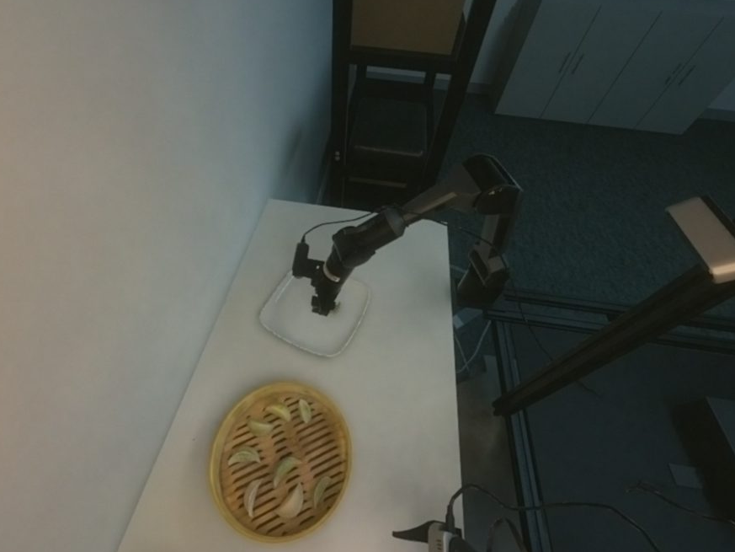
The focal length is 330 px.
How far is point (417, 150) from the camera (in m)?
1.694
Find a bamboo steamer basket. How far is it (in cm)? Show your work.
Position in the image: (241, 516)
Opposite edges: (209, 462), (351, 462)
Size in the image = 351 - 209 = 142 px
Physical size ≈ 26.3 cm
Distance = focal length * physical size / size in the image = 330 * 26.3 / 142 = 61.1 cm
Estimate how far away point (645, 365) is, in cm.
82.0
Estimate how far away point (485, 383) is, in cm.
126.5
